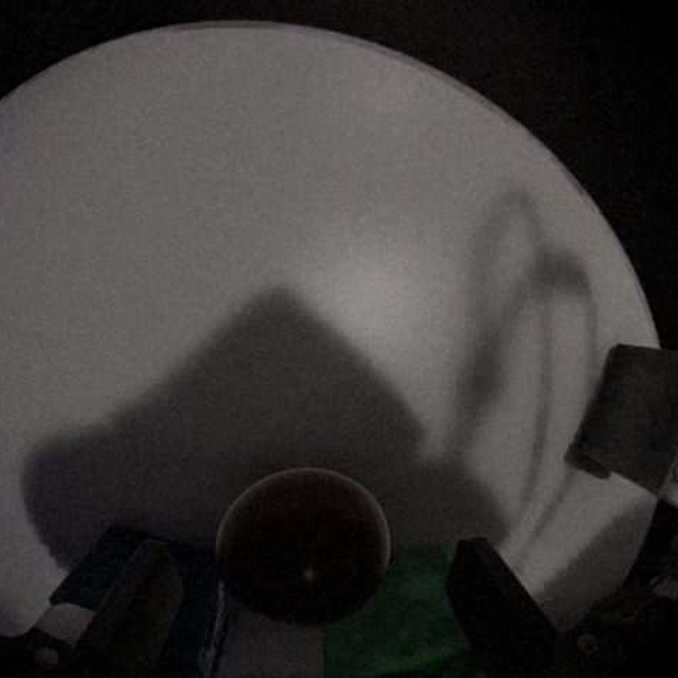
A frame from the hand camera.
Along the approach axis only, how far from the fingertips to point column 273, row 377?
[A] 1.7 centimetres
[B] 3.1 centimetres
B
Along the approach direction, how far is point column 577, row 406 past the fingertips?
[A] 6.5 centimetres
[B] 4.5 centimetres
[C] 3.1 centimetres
C
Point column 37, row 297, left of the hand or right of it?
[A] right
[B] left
B
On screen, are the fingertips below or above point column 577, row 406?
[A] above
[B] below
B
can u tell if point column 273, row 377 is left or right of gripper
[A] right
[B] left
B
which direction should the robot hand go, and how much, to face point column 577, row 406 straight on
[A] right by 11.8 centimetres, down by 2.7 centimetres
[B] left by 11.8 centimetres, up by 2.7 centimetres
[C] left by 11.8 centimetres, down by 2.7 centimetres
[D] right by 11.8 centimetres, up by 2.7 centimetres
D
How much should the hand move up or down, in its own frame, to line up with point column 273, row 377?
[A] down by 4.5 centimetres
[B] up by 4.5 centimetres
B
